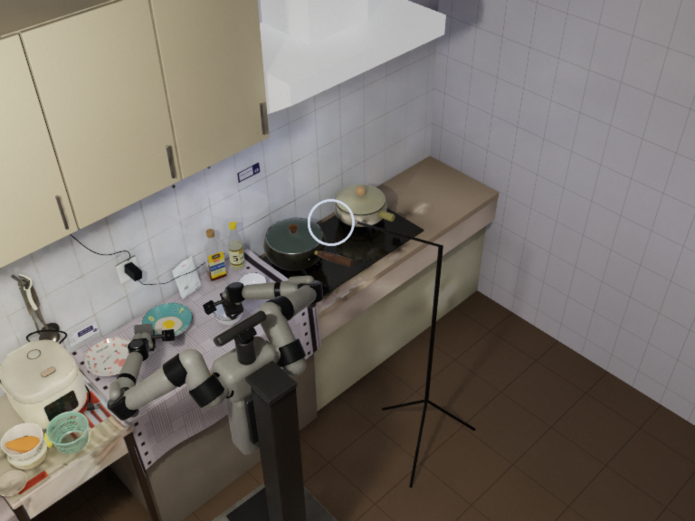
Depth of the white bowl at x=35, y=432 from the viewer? approximately 2.64 metres
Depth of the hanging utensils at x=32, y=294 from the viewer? approximately 2.68 metres
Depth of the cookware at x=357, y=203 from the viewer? approximately 3.57 metres
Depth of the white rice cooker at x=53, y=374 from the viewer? approximately 2.66 metres
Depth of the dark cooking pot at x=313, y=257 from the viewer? approximately 3.34 metres
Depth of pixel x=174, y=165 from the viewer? approximately 2.51 metres
